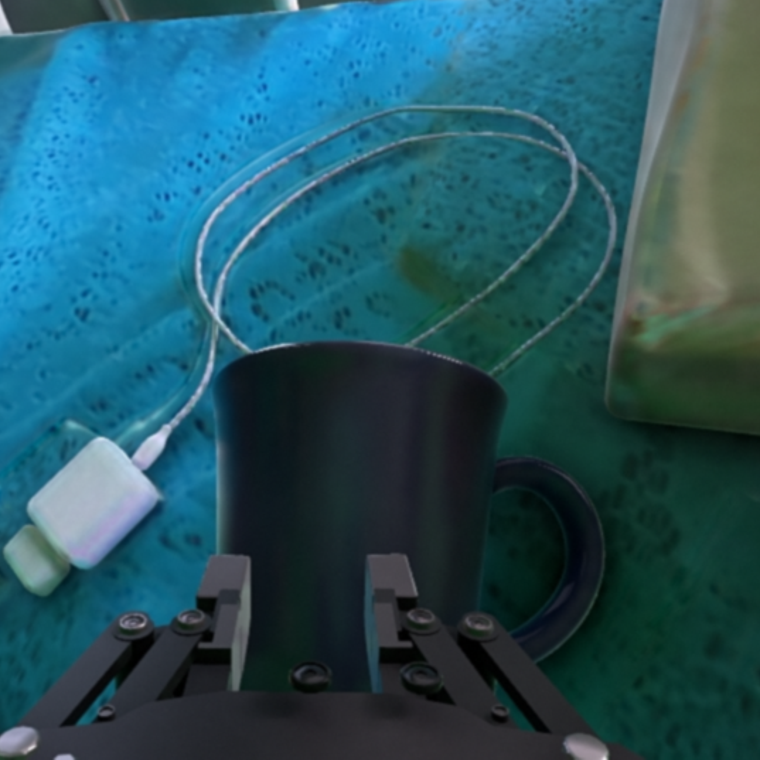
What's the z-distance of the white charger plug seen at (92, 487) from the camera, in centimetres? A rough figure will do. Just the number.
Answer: 31
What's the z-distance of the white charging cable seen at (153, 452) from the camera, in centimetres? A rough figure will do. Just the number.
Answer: 32
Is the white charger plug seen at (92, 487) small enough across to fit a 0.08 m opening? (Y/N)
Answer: Y
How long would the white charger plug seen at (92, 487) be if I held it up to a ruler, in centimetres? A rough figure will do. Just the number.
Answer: 6
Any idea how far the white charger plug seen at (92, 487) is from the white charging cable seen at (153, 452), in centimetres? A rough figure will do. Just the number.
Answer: 3
